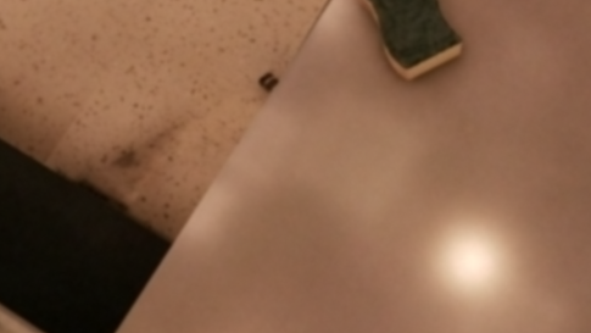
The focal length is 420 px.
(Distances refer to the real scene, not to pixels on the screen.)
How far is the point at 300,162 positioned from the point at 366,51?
0.14 metres

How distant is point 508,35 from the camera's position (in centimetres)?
41.4

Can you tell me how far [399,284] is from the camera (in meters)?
0.39

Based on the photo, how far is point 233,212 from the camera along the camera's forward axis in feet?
1.52

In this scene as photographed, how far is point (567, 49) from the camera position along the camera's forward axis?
1.285 feet

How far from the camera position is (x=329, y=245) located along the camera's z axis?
0.42 meters

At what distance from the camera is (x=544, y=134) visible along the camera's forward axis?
0.38m

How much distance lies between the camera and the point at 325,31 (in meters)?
0.48

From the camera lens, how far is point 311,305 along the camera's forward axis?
41.6cm

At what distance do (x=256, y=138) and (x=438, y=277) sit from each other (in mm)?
237

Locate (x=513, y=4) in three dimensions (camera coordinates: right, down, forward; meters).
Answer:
(0.232, -0.176, 0.420)

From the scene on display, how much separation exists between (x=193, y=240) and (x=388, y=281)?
202 millimetres

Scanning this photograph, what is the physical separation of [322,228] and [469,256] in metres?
0.15

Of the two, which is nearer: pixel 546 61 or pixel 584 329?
pixel 584 329

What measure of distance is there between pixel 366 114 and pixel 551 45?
20.9 cm

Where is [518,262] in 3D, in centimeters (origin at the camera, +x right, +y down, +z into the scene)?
(21.3, 9.2, 36.2)

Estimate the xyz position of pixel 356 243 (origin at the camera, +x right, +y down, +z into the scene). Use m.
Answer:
(0.062, 0.076, 0.416)

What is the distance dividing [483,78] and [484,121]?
0.05 meters

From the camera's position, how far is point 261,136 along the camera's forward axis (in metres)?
0.47
